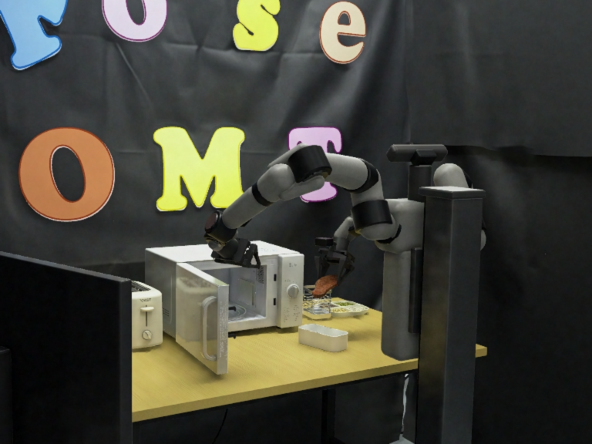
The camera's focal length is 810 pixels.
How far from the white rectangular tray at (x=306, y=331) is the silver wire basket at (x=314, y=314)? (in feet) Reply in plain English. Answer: Estimated: 1.0 ft.
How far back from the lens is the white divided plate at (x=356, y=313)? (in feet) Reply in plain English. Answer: 9.4 ft or so.
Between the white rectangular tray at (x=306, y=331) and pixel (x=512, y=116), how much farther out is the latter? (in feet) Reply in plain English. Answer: by 1.4 ft
